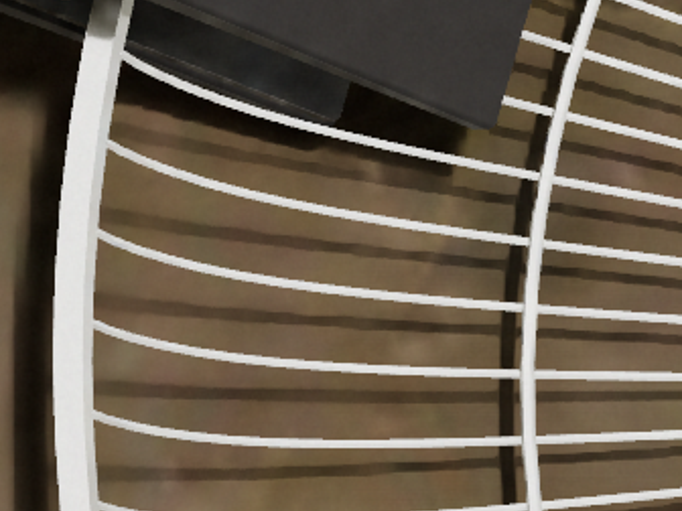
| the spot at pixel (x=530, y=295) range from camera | 83 centimetres |
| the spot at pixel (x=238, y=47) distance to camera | 83 centimetres |
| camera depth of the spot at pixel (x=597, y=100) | 87 centimetres |
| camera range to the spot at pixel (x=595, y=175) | 86 centimetres |
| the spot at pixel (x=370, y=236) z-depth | 87 centimetres |
